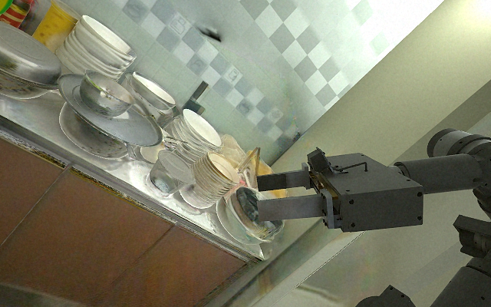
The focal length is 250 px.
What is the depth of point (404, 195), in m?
0.254
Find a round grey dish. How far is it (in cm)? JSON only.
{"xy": [124, 128], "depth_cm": 77.7}
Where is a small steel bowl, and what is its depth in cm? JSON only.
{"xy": [118, 106], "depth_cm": 71.1}
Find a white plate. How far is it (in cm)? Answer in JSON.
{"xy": [196, 129], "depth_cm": 115.7}
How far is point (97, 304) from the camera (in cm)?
102.9
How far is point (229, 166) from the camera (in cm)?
106.3
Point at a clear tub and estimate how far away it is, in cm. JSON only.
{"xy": [167, 181], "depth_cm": 82.8}
